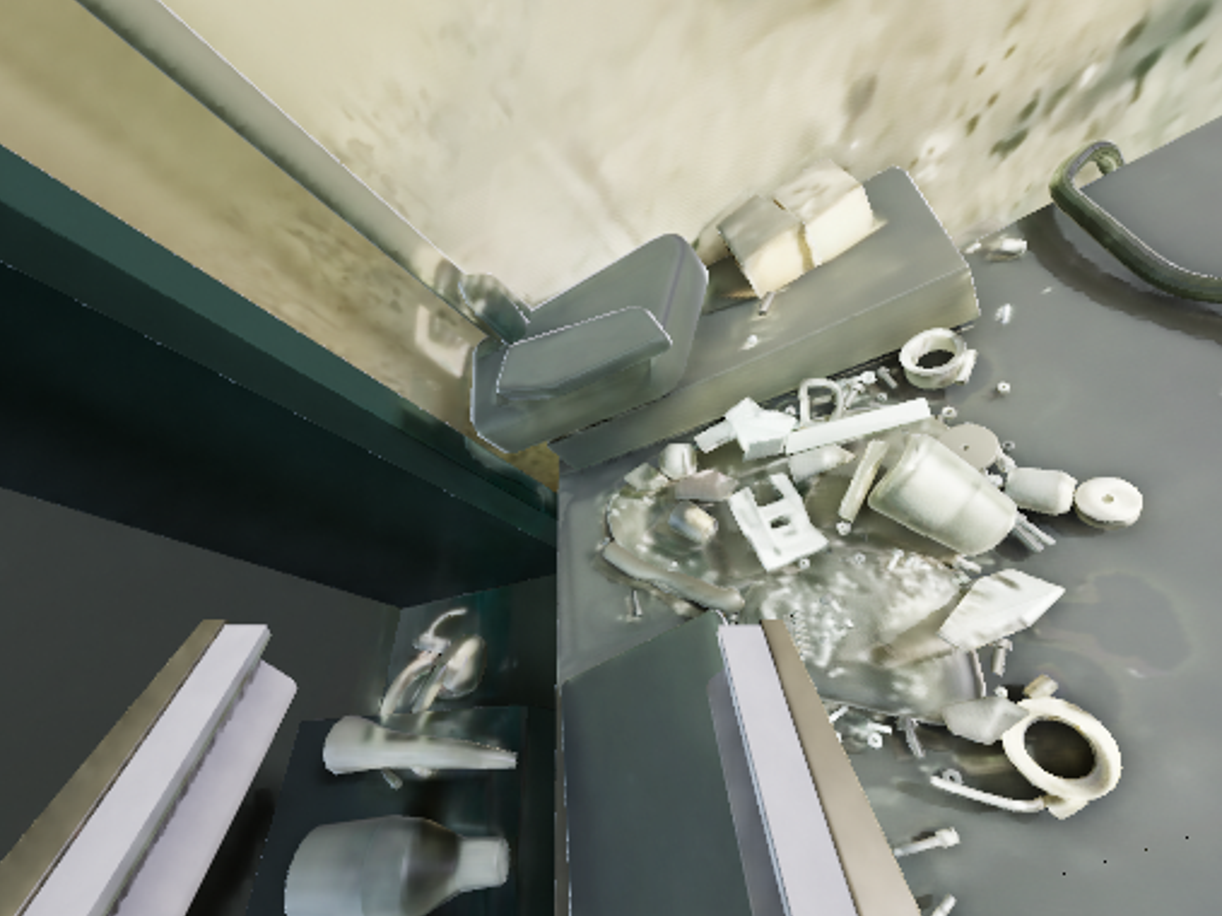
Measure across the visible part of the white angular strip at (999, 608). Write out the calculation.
Physical size ≈ 2.3 cm
Opposite edges: (985, 577), (1010, 633)
Size in pixels = √((1010 − 985)² + (633 − 577)²) = 61 px
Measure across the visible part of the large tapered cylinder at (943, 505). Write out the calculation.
Physical size ≈ 3.0 cm
Opposite edges: (924, 534), (971, 466)
Size in pixels = √((971 − 924)² + (534 − 466)²) = 83 px
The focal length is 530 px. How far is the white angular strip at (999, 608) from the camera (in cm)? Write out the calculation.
Depth = focal length × physical size / size in pixels = 530 × 2.3 / 61 = 20.0 cm
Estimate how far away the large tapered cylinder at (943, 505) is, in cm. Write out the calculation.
Depth = focal length × physical size / size in pixels = 530 × 3.0 / 83 = 19.2 cm
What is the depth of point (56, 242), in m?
0.215
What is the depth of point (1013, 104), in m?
0.282
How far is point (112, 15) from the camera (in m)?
0.212
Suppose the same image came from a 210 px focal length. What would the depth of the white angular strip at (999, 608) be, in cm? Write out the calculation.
Depth = focal length × physical size / size in pixels = 210 × 2.3 / 61 = 7.9 cm
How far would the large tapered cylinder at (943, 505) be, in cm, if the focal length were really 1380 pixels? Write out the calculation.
Depth = focal length × physical size / size in pixels = 1380 × 3.0 / 83 = 49.9 cm
